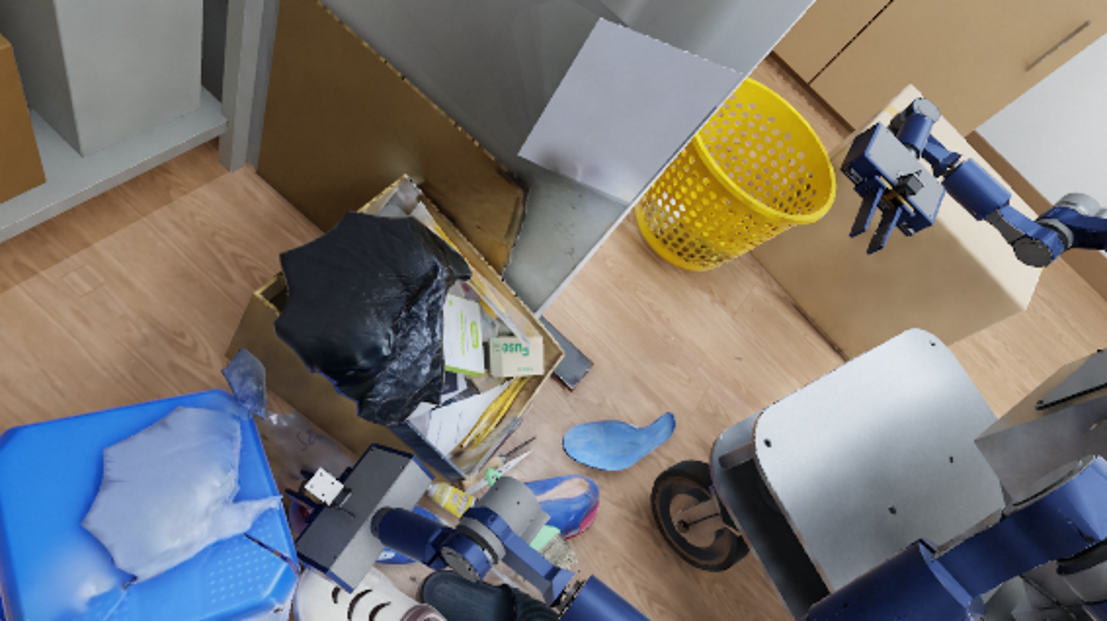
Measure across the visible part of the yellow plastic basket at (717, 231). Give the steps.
Actual size: about 39.1 cm
Edges: (677, 267), (806, 122)
Size in pixels = sqrt((806 - 677)^2 + (267 - 122)^2) = 194 px
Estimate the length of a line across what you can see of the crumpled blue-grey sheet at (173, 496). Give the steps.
Actual size: about 12.7 cm
Edges: (138, 433), (204, 550)
Size in pixels = sqrt((204 - 138)^2 + (550 - 433)^2) = 134 px
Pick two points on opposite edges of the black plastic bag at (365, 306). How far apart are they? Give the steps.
Actual size: about 21.5 cm
Edges: (343, 396), (388, 217)
Size in pixels = sqrt((388 - 343)^2 + (396 - 217)^2) = 185 px
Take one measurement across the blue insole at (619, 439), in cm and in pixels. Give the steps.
Actual size: about 8.3 cm
Edges: (617, 420), (623, 468)
Size in pixels = sqrt((623 - 617)^2 + (468 - 420)^2) = 48 px
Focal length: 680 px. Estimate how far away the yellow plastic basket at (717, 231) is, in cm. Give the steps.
Distance from the camera = focal length * actual size / size in pixels = 680 * 39.1 / 194 = 137.1 cm
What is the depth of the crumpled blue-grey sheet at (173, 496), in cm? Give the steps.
Distance from the camera = focal length * actual size / size in pixels = 680 * 12.7 / 134 = 64.4 cm
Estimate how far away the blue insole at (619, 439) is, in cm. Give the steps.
Distance from the camera = focal length * actual size / size in pixels = 680 * 8.3 / 48 = 117.6 cm
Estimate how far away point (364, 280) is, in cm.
71.5
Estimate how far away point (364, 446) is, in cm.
95.7
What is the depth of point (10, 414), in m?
0.848
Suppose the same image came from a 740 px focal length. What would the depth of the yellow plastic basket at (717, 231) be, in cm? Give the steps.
Distance from the camera = focal length * actual size / size in pixels = 740 * 39.1 / 194 = 149.1 cm
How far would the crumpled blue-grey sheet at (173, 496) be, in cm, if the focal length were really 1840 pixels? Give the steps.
Distance from the camera = focal length * actual size / size in pixels = 1840 * 12.7 / 134 = 174.4 cm
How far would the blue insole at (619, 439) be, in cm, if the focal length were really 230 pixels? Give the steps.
Distance from the camera = focal length * actual size / size in pixels = 230 * 8.3 / 48 = 39.8 cm
